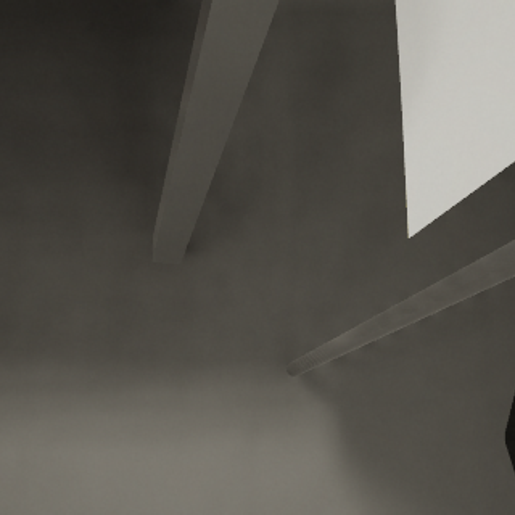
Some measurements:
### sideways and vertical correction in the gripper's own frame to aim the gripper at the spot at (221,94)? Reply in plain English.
The sideways and vertical offset from the gripper's axis to the spot at (221,94) is 15 millimeters to the right and 72 millimeters down.

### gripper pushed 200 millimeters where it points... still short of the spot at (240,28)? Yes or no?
Yes.

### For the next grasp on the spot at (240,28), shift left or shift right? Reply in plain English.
From the hand's current position, the spot at (240,28) is to the right.

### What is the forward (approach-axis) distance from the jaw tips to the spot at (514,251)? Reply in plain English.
The approach depth from the fingertips to the spot at (514,251) is about 267 millimeters.

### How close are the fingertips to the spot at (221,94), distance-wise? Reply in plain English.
The spot at (221,94) sits 422 millimeters from the gripper's fingertips.

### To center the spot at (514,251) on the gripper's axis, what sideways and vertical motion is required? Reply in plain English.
In the gripper's frame, pointing the fingers straight at the spot at (514,251) calls for a shift of 188 millimeters to the right and 122 millimeters down.

